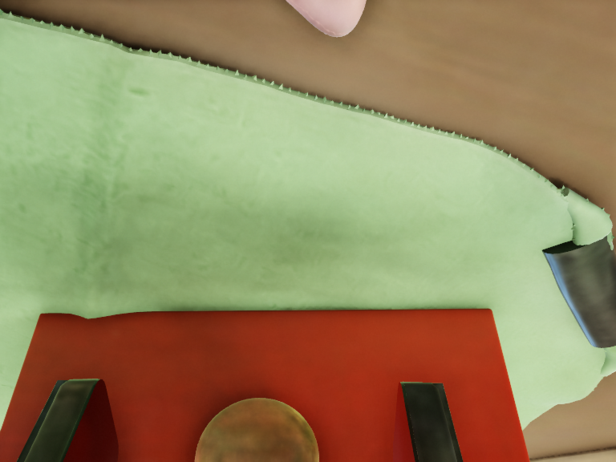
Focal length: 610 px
Let me know the depth of the point at (x=490, y=216). Answer in a sentence.
Answer:
That's 12.9 cm.
does the point at (x=533, y=318) sit closer to the lens than the point at (x=562, y=53) does
(Y/N)
Answer:
N
Which of these is closer to the viewer: the point at (x=23, y=4) or the point at (x=231, y=334)? Answer in a sentence.
Answer:
The point at (x=23, y=4) is in front.
What's the depth to the point at (x=131, y=292)? Tell me briefly.
Answer:
Looks like 14.9 cm.
Depth reading at the point at (x=329, y=321)? Tell me briefly.
Answer:
Roughly 15.3 cm from the viewpoint.
